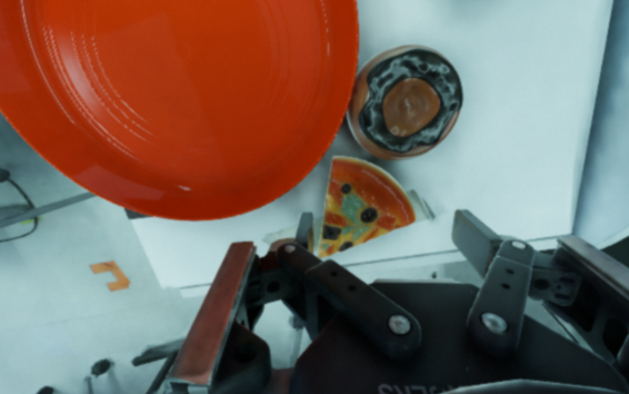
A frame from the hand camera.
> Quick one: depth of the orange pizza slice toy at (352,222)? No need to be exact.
Maybe 0.16 metres.
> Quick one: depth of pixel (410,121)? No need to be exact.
Maybe 0.13 metres.
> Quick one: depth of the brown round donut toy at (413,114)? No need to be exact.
Maybe 0.13 metres.
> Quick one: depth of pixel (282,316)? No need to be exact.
Maybe 1.31 metres.
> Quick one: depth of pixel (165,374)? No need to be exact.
Maybe 1.24 metres.
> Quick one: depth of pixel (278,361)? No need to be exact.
Maybe 1.43 metres.
